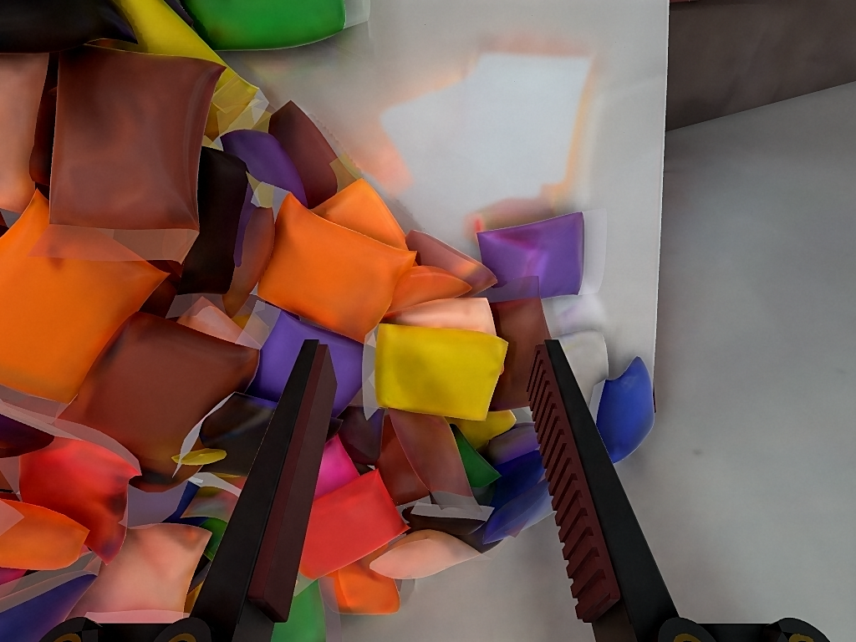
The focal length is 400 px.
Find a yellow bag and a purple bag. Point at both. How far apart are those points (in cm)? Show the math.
Yellow bag: pixel (422, 384), depth ~ 19.5 cm
Purple bag: pixel (579, 257), depth ~ 21.4 cm
Difference in the image plane ~ 10.5 cm
Depth difference = 21.4 - 19.5 = 1.9 cm
Distance = sqrt(difference in the image plane**2 + depth difference**2) = sqrt(10.5**2 + 1.9**2) = 10.7 cm
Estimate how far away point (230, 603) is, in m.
0.08
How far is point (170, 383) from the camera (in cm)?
15.5
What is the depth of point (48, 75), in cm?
13.3
